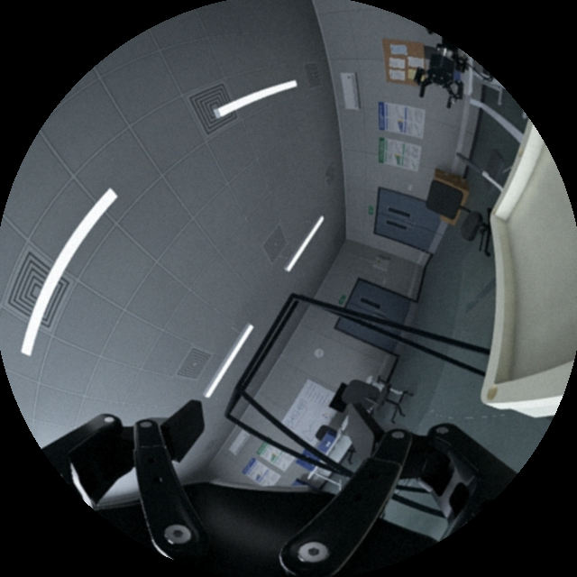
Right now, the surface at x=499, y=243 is 40.2 centimeters from the gripper tips.
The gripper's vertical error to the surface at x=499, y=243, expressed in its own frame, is 16.0 centimeters up.
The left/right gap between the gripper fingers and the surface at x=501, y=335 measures 27.7 centimeters to the right.
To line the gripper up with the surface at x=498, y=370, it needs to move 25.6 centimeters to the right.
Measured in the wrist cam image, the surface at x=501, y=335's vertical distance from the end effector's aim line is 2.1 centimeters up.
